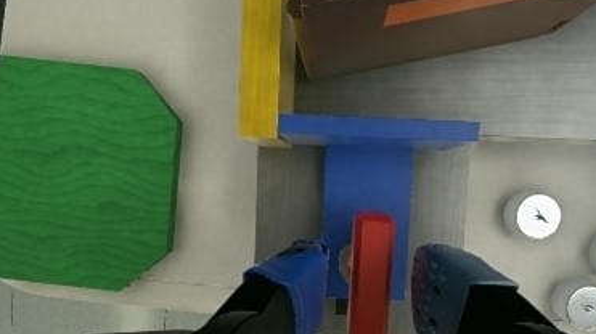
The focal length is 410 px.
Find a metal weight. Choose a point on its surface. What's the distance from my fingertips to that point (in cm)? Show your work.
Where the fingertips would meet: pixel (369, 260), depth ≈ 13.0 cm
Metal weight: pixel (534, 212), depth ≈ 21.2 cm
Forward = object depth − fingertip depth = 21.2 − 13.0 = 8.2 cm
Right of the fingertips ≈ 9.3 cm
Down from the fingertips ≈ -1.4 cm
Distance = √(forward² + right² + down²) = √(8.2² + 9.3² + (-1.4)²) = 12.5 cm
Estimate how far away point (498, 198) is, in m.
0.227
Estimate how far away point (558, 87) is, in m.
0.163
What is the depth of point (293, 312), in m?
0.104
